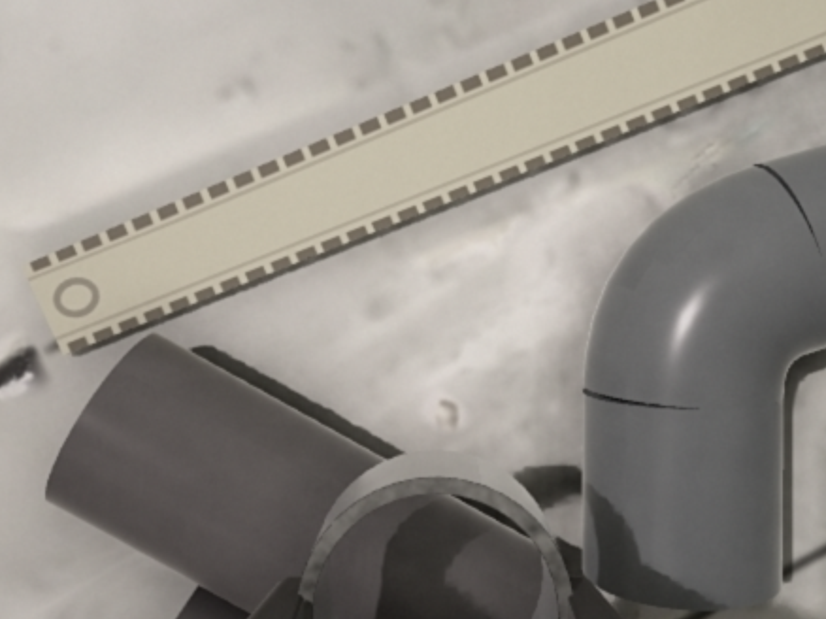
Depth to the grey pipe elbow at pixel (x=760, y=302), please.
12.4 cm.
How far in front of the tool tip does the long flat beige strip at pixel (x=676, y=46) sit along the tool axis, ignoring sideways offset?
7.3 cm.
Give the horizontal offset in the image from the fingertips to the long flat beige strip.
Right 4.0 cm.
The grey pipe elbow: left or right of the hand?
Right.
